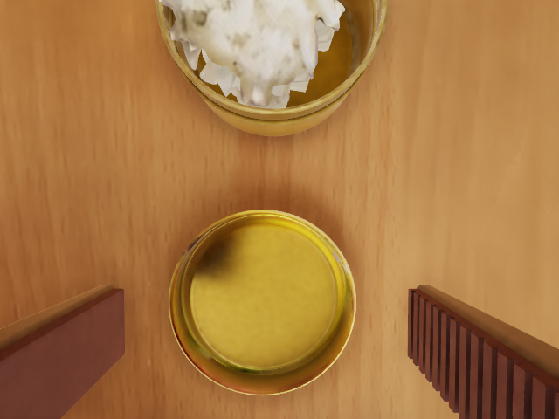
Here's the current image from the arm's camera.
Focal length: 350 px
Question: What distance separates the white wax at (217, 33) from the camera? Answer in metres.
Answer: 0.10 metres

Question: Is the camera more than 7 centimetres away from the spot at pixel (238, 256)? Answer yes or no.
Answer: Yes

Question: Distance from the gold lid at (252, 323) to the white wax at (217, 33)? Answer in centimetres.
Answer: 10 centimetres

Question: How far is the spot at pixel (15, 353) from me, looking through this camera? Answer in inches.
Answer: 2 inches

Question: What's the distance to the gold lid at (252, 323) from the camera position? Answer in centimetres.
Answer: 13 centimetres

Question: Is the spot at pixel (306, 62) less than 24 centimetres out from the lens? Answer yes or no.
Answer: Yes

